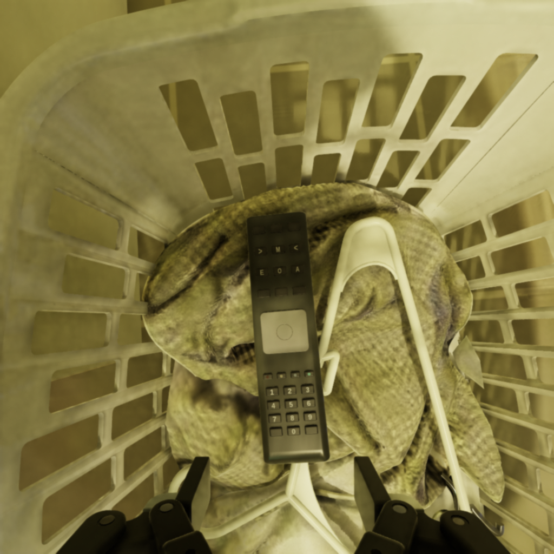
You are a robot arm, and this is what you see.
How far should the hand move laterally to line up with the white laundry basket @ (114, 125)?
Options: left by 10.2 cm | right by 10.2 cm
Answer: left by 10.2 cm
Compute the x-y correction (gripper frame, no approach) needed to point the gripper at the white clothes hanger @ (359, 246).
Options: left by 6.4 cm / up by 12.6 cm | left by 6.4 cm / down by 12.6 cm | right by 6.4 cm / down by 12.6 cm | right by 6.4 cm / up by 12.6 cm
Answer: right by 6.4 cm / up by 12.6 cm
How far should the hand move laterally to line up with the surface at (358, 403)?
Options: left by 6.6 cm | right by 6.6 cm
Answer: right by 6.6 cm
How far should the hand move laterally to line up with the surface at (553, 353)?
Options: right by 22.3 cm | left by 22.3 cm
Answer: right by 22.3 cm
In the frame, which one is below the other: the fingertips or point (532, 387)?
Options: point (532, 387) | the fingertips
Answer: the fingertips
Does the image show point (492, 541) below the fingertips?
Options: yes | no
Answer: yes
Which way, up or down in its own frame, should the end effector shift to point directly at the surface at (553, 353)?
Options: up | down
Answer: up
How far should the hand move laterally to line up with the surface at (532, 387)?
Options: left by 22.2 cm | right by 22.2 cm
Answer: right by 22.2 cm
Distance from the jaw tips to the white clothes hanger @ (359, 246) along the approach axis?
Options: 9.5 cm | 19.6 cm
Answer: 9.5 cm
